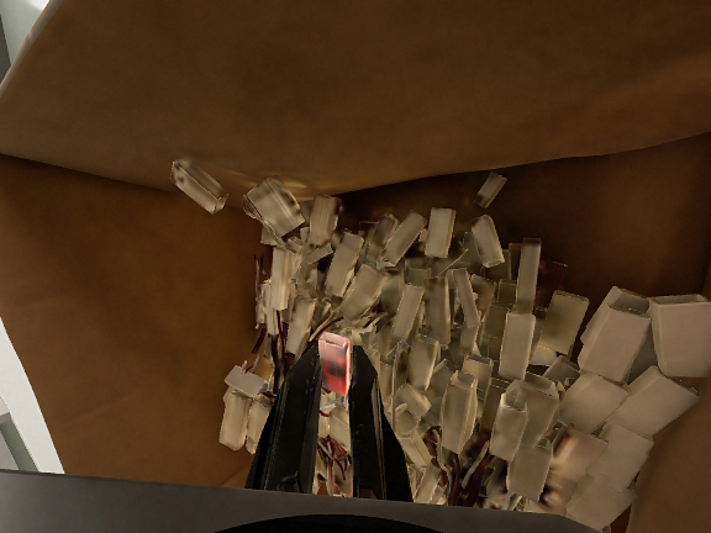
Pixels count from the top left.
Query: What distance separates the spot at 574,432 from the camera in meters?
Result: 0.107 m
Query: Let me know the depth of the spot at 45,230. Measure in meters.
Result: 0.139 m
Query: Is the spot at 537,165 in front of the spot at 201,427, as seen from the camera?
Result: yes
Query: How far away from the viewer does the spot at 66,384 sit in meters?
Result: 0.155 m
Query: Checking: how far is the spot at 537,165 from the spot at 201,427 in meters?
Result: 0.279 m
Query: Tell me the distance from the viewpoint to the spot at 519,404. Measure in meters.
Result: 0.104 m
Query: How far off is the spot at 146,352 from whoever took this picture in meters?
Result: 0.184 m
